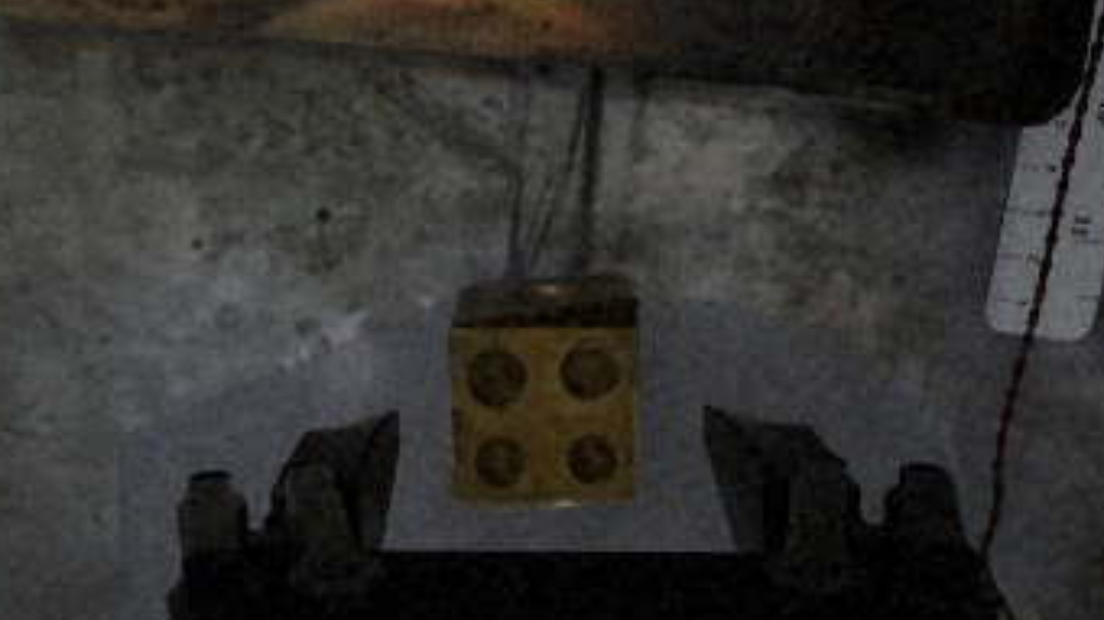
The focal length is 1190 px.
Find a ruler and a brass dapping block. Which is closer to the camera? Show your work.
Ruler: pixel (1076, 267), depth ≈ 26.4 cm
Brass dapping block: pixel (511, 452), depth ≈ 23.8 cm
Comparison: 23.8 < 26.4
Answer: brass dapping block
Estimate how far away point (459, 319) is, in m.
0.238
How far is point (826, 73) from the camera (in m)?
0.231
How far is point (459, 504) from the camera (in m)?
0.241
